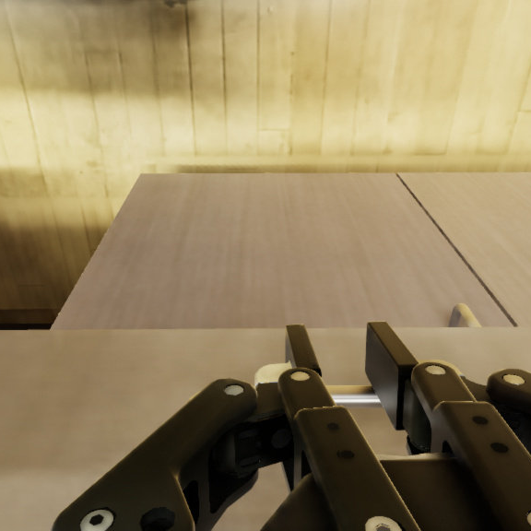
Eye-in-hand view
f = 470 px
<question>What's the lateral misalignment of the surface at (429,252) relative to the jaws?
A) left 190 millimetres
B) right 190 millimetres</question>
<answer>B</answer>
<question>if the hand moves 200 millimetres straight ahead, does it still fall short of the surface at (429,252)
A) No
B) Yes</question>
<answer>B</answer>
<question>What is the fingertip distance to the surface at (472,321)?
A) 883 millimetres
B) 488 millimetres
C) 270 millimetres</question>
<answer>C</answer>
<question>Fingertips to the surface at (120,266): how far?
A) 256 millimetres
B) 404 millimetres
C) 1007 millimetres
D) 638 millimetres</question>
<answer>B</answer>
